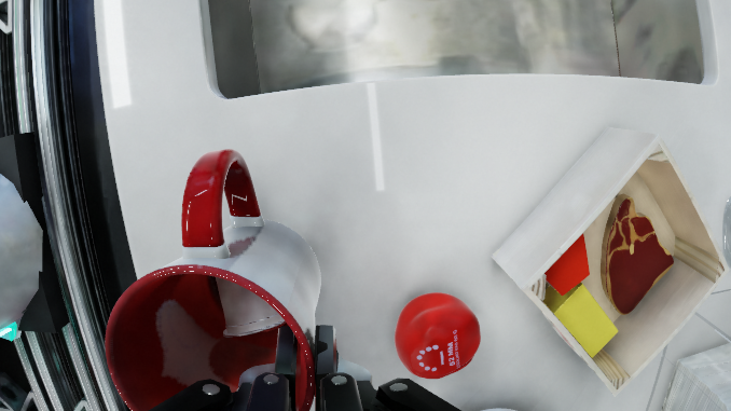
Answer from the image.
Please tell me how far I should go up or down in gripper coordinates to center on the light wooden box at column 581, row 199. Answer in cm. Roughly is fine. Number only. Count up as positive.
+5
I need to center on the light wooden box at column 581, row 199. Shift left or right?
right
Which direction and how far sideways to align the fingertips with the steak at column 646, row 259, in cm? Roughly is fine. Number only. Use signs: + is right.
+26
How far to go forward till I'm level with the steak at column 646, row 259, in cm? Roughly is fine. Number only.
9
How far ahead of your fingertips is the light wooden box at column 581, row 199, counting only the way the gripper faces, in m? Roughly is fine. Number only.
0.07
